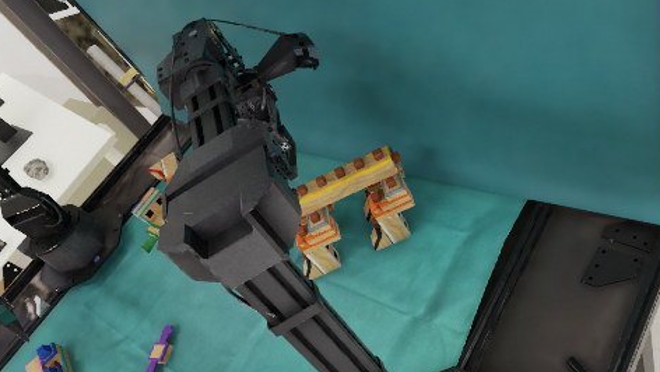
Q1. What distance is the orange-edged toy block at column 379, row 206 from the camera at? Use a full sentence.
A1. From where the picture was taken, the orange-edged toy block at column 379, row 206 is about 818 millimeters away.

Q2. Estimate depth: the point at column 580, row 308. Use a full sentence.
A2. The depth at the point at column 580, row 308 is 678 millimeters.

Q3. camera-to-point at column 436, row 210 minus camera-to-point at column 302, row 285? Use a full sentence.
A3. The range offset of the point at column 436, row 210 beyond the point at column 302, row 285 is 475 millimeters.

Q4. What's the camera depth reading for the point at column 284, row 360? Use a full sentence.
A4. From the viewpoint of this photo, the point at column 284, row 360 is 849 millimeters away.

